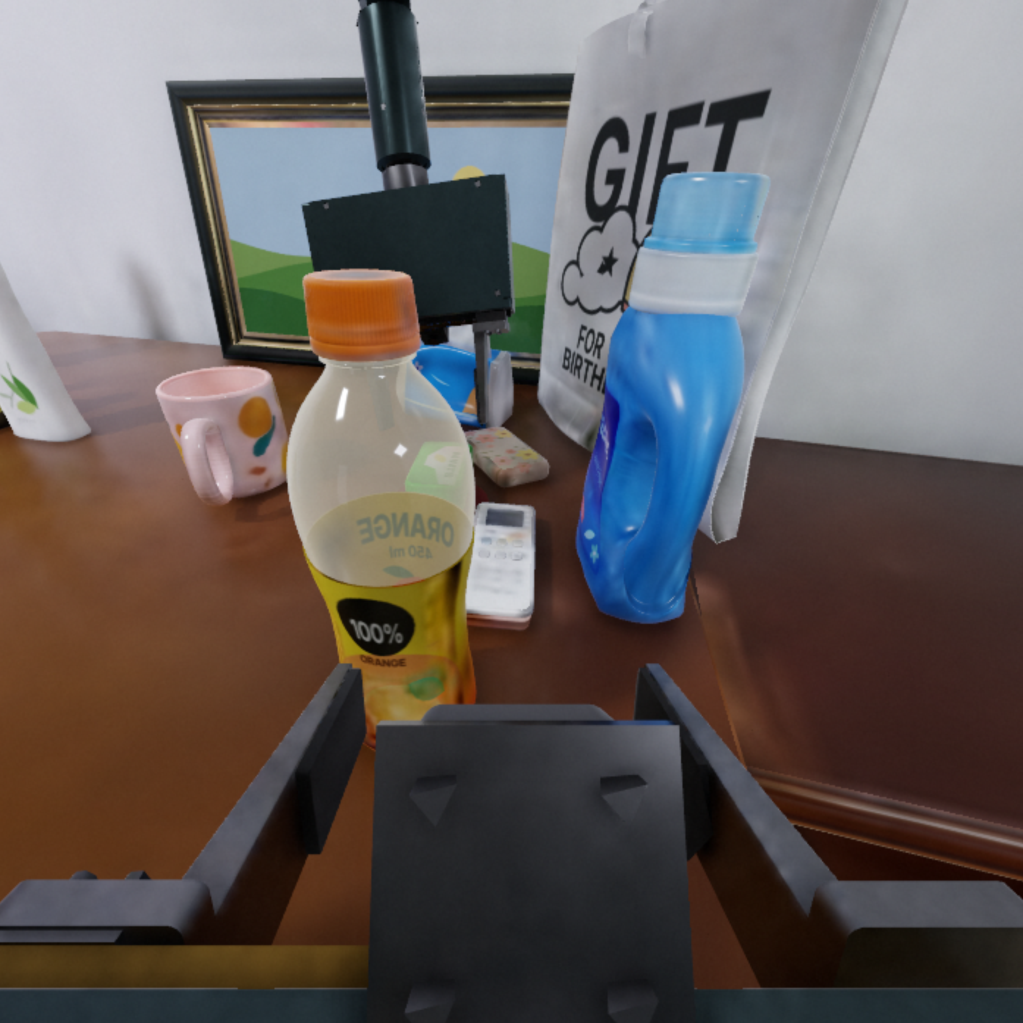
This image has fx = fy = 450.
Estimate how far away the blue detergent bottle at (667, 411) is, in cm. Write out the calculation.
Physical size ≈ 20.4 cm
Edges: (630, 620), (696, 254)
Size in pixels = √((696 − 630)² + (620 − 254)²) = 372 px
Distance from the camera = focal length × physical size / size in pixels = 450 × 20.4 / 372 = 24.7 cm
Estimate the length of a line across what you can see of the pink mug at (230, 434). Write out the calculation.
Physical size ≈ 13.3 cm
Edges: (208, 368), (250, 495)
Size in pixels = √((250 − 208)² + (495 − 368)²) = 134 px
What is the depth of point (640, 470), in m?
0.28
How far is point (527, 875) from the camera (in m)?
0.04
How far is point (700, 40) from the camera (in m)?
0.32
